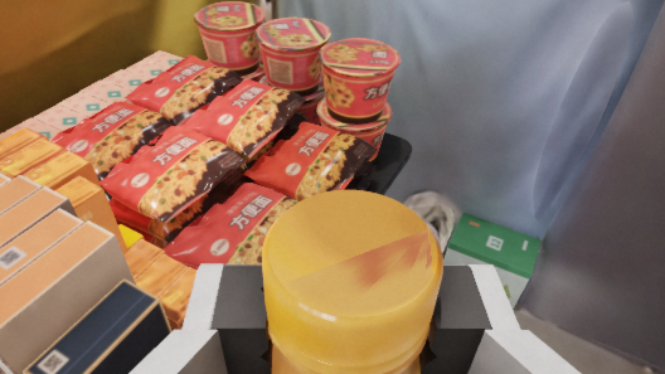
gap between jaw tips and the long carton located at (90, 257)? Report lengths in mm. Reply in plain English.
It measures 315 mm.
